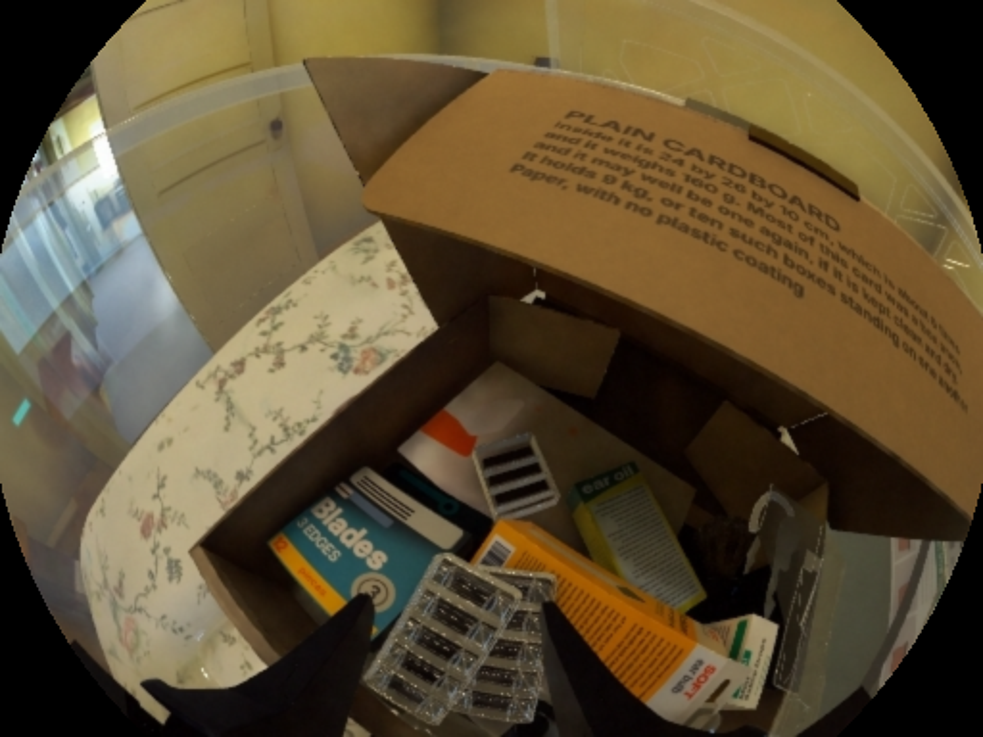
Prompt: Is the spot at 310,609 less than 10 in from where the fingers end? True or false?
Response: True.

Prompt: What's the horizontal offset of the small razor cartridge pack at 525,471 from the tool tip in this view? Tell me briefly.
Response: Roughly 1.3 in to the right.

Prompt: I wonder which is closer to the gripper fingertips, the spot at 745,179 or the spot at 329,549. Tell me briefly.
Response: The answer is the spot at 329,549.

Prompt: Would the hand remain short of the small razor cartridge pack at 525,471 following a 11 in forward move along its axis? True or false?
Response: False.

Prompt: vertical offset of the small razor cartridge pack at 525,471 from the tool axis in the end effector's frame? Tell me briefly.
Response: Move the gripper 0.4 in down.

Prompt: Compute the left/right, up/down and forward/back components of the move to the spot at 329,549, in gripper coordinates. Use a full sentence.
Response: It's 2.8 in to the left, 1.0 in down and 2.0 in forward in the gripper's frame.

